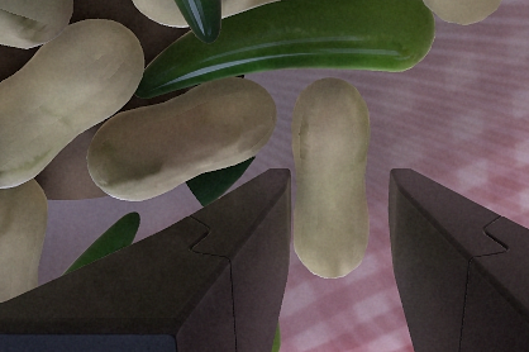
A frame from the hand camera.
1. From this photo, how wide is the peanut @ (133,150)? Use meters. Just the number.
0.014
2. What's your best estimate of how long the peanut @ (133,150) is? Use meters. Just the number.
0.034
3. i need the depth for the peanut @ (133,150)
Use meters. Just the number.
0.128
